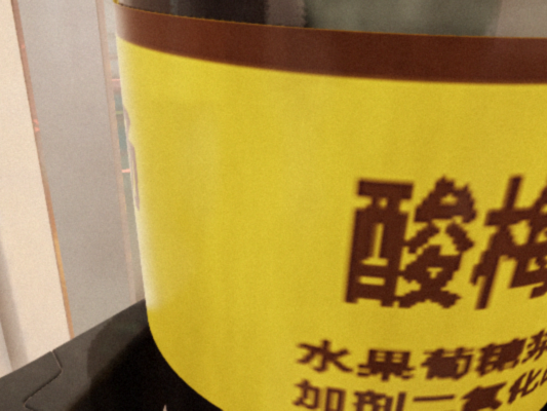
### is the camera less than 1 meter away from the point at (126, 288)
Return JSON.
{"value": true}

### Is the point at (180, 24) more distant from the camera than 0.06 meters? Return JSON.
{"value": false}

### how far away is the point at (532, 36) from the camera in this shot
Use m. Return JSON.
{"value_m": 0.038}

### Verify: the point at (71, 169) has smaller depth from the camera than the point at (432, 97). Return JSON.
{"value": false}

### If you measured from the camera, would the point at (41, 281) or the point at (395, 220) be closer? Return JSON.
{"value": "point at (395, 220)"}

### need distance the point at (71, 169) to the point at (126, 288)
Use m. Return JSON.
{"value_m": 0.145}

